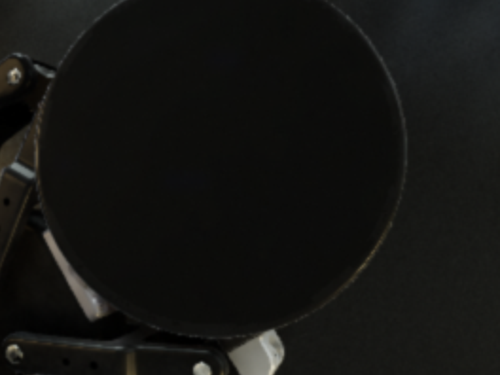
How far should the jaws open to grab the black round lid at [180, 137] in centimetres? roughly 8.0 cm
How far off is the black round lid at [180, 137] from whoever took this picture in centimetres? roughly 12.2 cm
